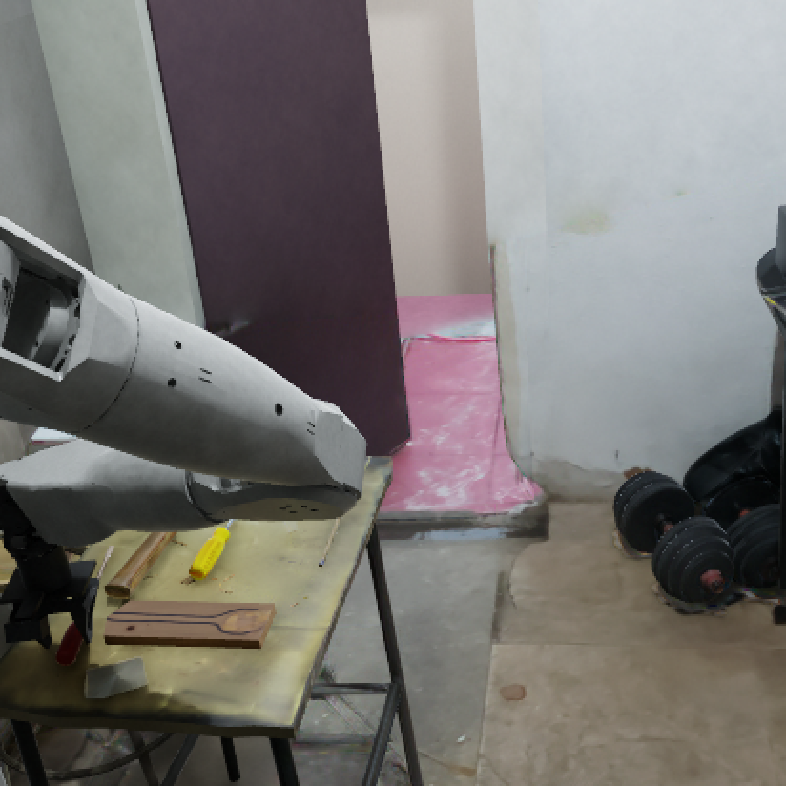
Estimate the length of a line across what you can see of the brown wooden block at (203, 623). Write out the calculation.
Physical size ≈ 22.1 cm
Edge pixels: (107, 621), (270, 626)
Size in the image = √((270 − 107)² + (626 − 621)²) = 163 px
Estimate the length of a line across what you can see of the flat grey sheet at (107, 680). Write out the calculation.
Physical size ≈ 7.0 cm
Edge pixels: (86, 686), (144, 671)
Size in the image = √((144 − 86)² + (686 − 671)²) = 60 px
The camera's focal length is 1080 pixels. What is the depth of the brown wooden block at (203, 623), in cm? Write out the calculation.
Depth = focal length × physical size / size in the image = 1080 × 22.1 / 163 = 146.4 cm
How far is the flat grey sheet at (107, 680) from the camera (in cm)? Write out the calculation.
Depth = focal length × physical size / size in the image = 1080 × 7.0 / 60 = 126.0 cm
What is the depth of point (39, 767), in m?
1.39
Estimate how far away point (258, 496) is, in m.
1.00
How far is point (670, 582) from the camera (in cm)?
239.5
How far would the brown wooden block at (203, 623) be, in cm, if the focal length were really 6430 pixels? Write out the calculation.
Depth = focal length × physical size / size in the image = 6430 × 22.1 / 163 = 871.8 cm
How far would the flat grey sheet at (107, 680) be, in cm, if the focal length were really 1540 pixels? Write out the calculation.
Depth = focal length × physical size / size in the image = 1540 × 7.0 / 60 = 179.7 cm
